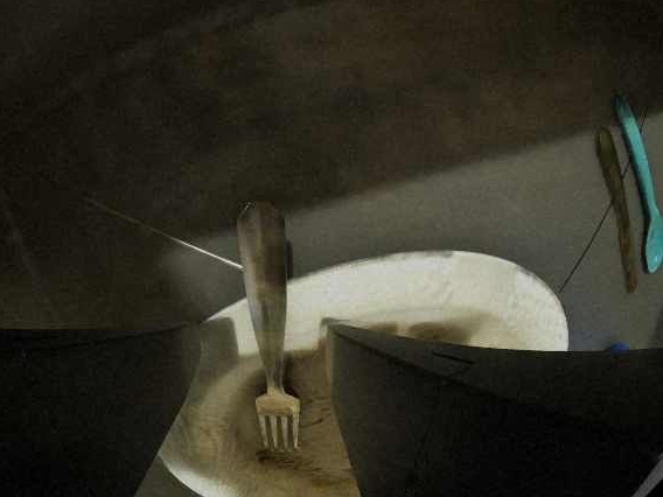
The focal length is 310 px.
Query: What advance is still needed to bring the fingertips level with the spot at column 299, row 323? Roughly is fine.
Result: 4 centimetres.
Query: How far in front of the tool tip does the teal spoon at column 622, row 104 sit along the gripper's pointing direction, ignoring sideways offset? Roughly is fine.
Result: 5 centimetres.
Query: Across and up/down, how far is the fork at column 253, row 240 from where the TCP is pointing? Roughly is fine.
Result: 0 centimetres left; 2 centimetres up.
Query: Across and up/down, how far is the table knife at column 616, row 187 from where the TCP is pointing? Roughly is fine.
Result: 22 centimetres right; 4 centimetres up.
